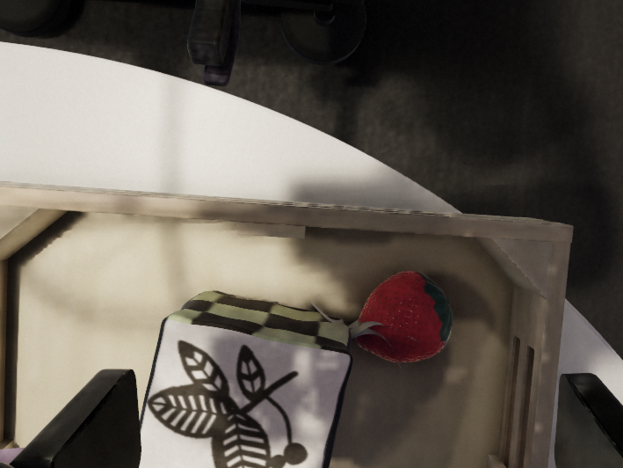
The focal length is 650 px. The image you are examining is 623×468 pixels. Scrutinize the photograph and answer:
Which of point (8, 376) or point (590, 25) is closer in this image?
point (8, 376)

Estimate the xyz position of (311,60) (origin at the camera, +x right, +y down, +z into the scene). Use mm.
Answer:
(1, -276, 1035)

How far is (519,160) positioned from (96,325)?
89.5 centimetres

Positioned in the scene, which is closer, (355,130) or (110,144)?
(110,144)

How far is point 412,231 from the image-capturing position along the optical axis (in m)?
0.294

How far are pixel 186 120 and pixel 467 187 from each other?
819mm

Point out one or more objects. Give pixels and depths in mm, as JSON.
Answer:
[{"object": "red strawberry", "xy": [405, 310], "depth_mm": 305}]

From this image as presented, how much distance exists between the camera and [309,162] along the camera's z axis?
344 mm

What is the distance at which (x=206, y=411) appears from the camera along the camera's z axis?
0.881 feet

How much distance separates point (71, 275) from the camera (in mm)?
341

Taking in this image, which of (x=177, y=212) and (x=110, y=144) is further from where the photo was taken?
(x=110, y=144)

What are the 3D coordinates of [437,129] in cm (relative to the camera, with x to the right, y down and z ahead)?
(21.2, -17.5, 108.1)

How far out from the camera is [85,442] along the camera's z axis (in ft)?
0.349

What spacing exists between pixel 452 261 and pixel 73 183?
20.2cm

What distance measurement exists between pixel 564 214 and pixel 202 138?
2.966 ft

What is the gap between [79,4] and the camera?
1.053 metres

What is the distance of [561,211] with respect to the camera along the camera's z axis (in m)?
1.097

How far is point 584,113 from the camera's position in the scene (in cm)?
108.2
